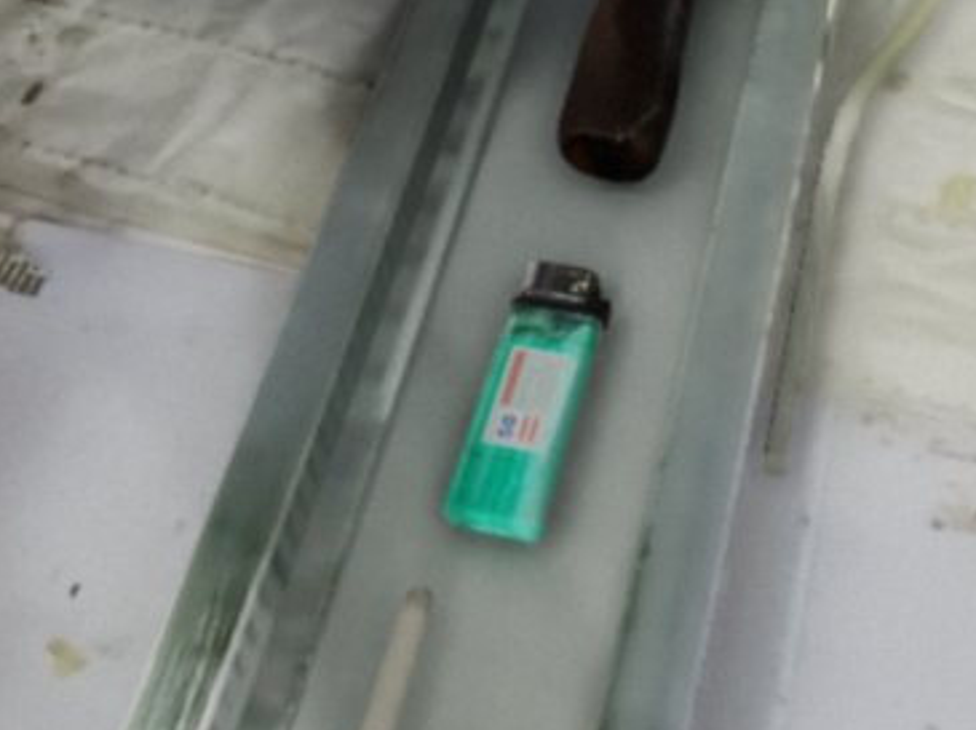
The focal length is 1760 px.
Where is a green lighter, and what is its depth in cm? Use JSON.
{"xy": [530, 410], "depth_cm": 45.0}
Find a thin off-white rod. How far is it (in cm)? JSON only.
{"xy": [391, 675], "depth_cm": 38.7}
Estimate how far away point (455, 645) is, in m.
0.43
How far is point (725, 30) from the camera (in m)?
0.54
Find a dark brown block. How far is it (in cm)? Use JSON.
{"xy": [616, 57], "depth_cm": 50.6}
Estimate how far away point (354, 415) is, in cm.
47.3
